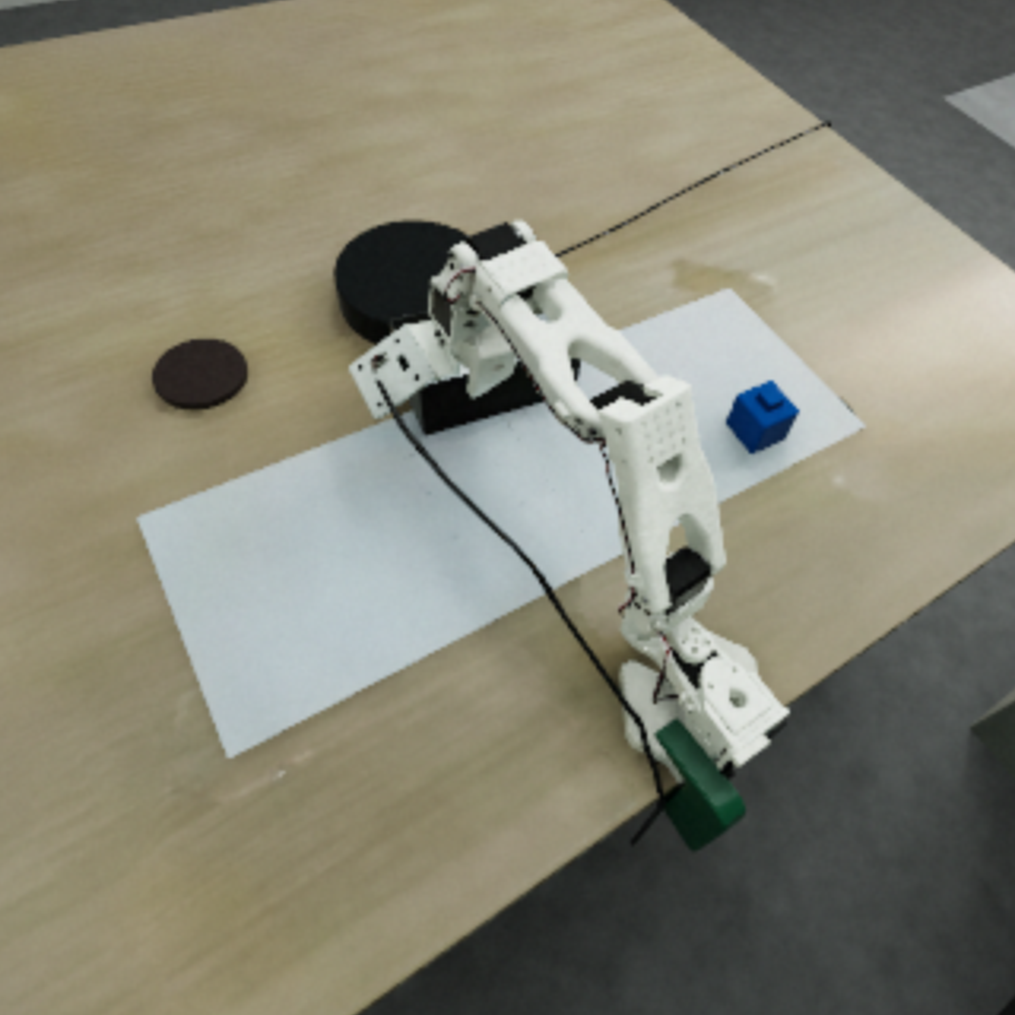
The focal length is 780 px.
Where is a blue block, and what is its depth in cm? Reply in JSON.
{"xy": [762, 410], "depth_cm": 68.4}
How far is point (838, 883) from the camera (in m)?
1.209
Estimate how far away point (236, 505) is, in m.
0.622
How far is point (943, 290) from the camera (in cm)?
88.0
